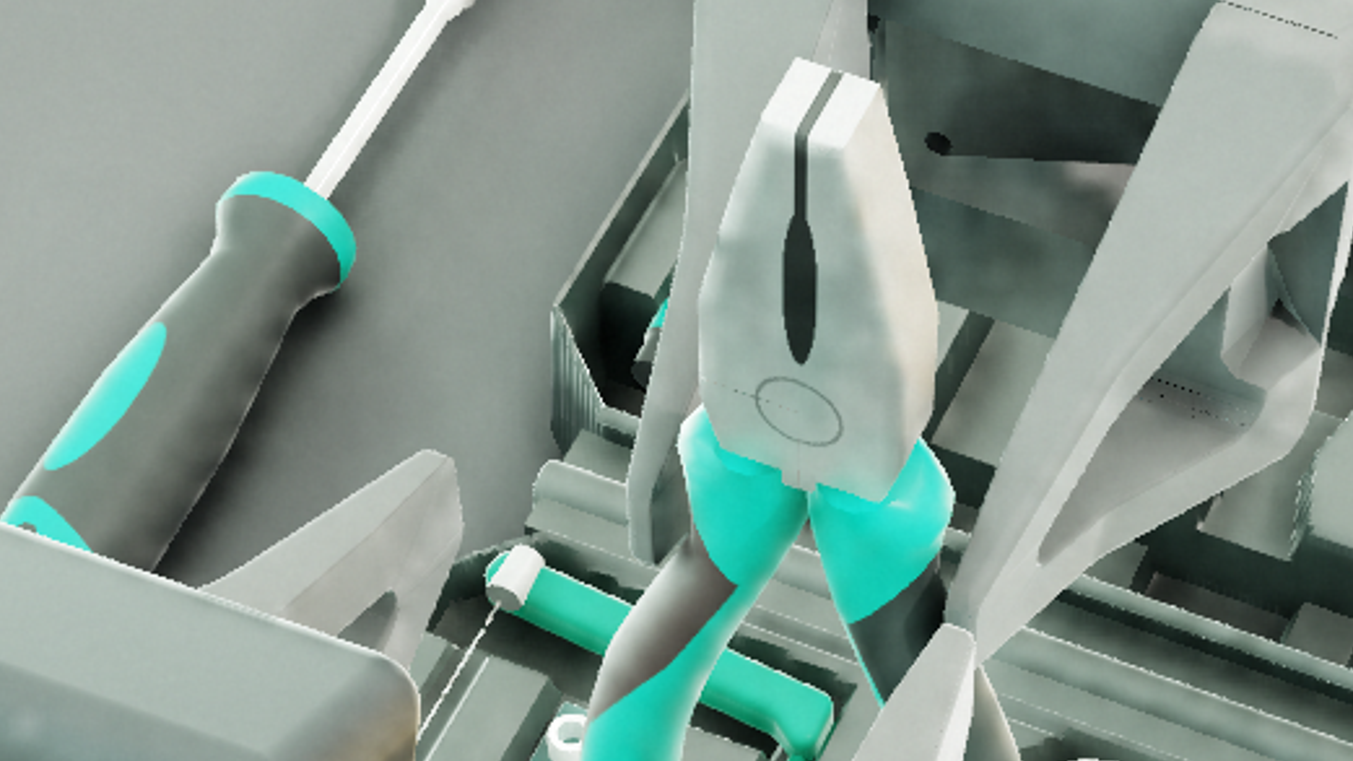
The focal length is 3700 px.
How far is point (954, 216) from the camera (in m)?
0.479
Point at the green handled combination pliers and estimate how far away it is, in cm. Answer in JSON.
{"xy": [803, 245], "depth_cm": 37.5}
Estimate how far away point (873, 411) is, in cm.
39.3
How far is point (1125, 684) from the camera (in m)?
0.651
